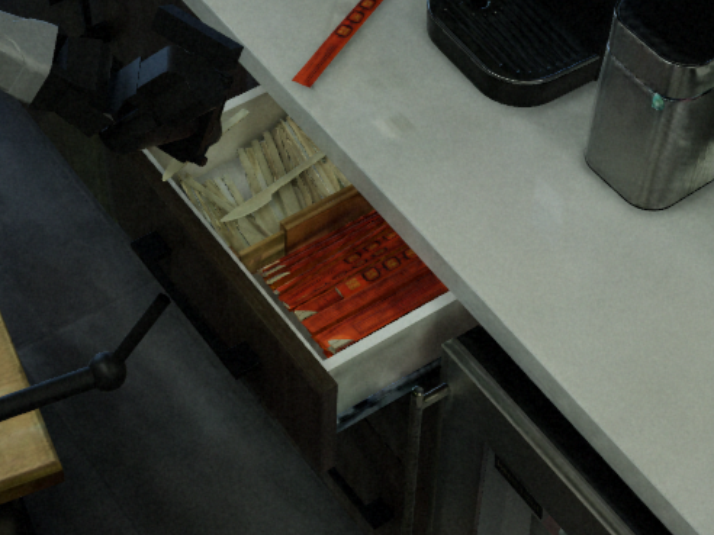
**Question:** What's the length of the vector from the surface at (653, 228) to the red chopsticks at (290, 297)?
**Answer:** 40 cm

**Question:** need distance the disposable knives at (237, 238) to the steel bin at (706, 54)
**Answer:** 59 cm

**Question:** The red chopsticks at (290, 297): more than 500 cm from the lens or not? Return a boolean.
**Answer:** False

